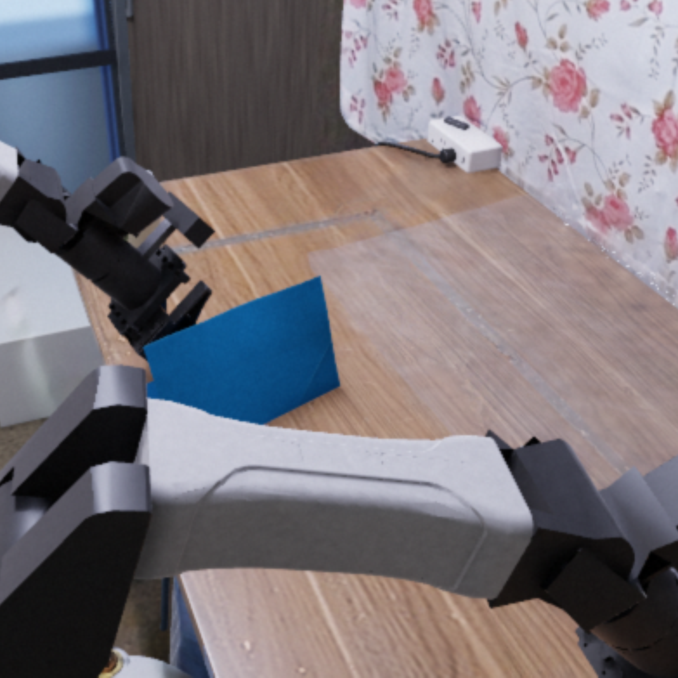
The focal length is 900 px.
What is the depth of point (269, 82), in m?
2.75
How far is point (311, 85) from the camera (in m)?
2.81
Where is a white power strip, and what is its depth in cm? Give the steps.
Pixel: (467, 149)
Edge pixels: (431, 121), (497, 168)
Size in the image = √((497 - 431)² + (168 - 121)²) = 81 px
Real size ≈ 14.7 cm
Distance from the camera = focal length · real size / size in the image = 900 · 14.7 / 81 = 163.3 cm
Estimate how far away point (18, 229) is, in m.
0.85
